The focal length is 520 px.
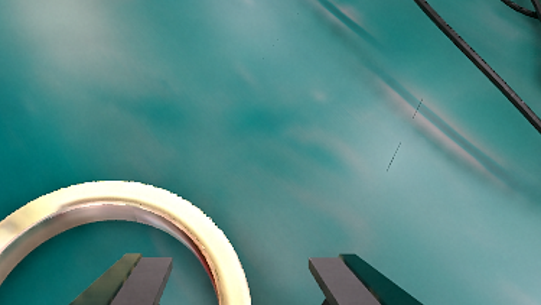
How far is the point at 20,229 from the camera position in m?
0.165

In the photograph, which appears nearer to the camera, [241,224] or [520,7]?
[241,224]

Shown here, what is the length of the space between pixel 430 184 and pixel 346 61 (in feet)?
0.222

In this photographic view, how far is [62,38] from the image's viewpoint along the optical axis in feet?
0.761

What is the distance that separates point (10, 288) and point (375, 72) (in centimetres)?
16.8

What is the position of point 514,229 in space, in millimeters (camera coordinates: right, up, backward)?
(87, -27, -194)

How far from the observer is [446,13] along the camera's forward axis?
0.258 metres

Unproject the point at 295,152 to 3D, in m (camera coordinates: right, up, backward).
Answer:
(0.009, 0.000, -0.206)

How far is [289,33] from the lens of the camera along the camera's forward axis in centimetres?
24.3

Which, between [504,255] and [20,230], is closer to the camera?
[20,230]

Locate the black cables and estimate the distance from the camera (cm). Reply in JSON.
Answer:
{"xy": [430, 12], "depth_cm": 18.0}

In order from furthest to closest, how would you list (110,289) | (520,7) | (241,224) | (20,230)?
(520,7), (241,224), (20,230), (110,289)

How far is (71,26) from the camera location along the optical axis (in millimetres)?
237

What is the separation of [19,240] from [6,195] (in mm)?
29

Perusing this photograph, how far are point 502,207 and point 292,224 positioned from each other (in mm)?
78

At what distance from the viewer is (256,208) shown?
191 millimetres

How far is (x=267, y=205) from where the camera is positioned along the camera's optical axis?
0.629ft

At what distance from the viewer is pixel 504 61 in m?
0.242
